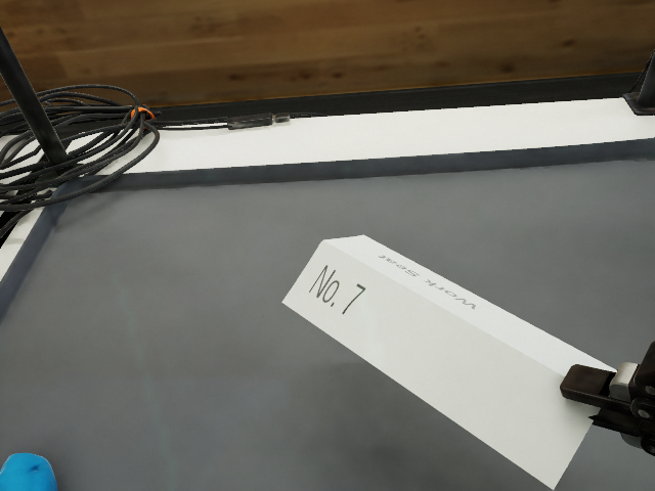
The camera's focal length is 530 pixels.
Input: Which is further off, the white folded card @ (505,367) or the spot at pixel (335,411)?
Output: the spot at pixel (335,411)
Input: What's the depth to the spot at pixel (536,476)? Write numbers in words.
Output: two hundred ninety-two millimetres
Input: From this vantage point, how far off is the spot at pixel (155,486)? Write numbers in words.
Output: four hundred six millimetres
